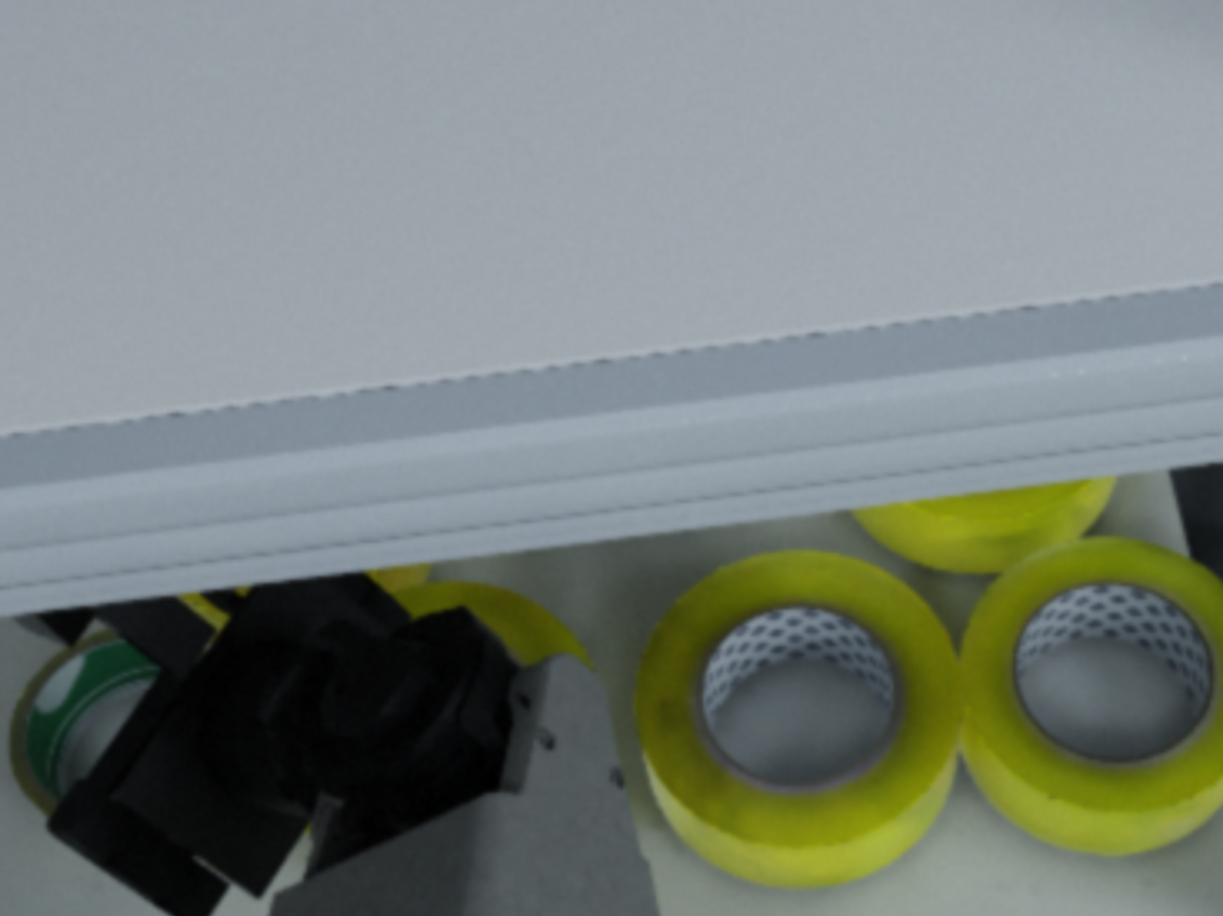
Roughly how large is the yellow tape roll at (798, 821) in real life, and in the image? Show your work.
True size ≈ 14.0 cm
Edges: (798, 550), (798, 889)
Size in pixels = 889 − 550 = 339 px
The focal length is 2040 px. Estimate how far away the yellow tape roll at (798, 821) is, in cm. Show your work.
Depth = focal length × true size ÷ size in pixels = 2040 × 14.0 ÷ 339 = 84.2 cm
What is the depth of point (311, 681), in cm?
63.6
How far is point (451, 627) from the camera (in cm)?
59.2
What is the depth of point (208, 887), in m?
0.71
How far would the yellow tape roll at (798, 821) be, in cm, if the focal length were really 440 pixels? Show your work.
Depth = focal length × true size ÷ size in pixels = 440 × 14.0 ÷ 339 = 18.2 cm
